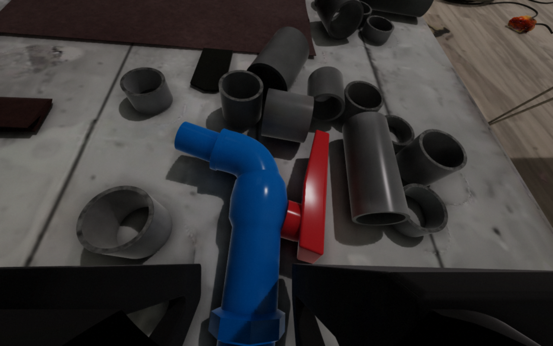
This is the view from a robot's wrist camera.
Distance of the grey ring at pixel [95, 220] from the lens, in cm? Its depth is about 8.0 centimeters.
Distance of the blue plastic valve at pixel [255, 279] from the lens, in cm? Its depth is about 7.2 centimeters.
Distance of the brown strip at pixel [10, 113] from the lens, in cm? Its depth is about 10.7 centimeters.
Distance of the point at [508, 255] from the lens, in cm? Its depth is about 11.2 centimeters.
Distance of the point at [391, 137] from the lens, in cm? Its depth is about 14.0 centimeters.
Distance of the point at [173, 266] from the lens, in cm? Its depth is about 6.3 centimeters.
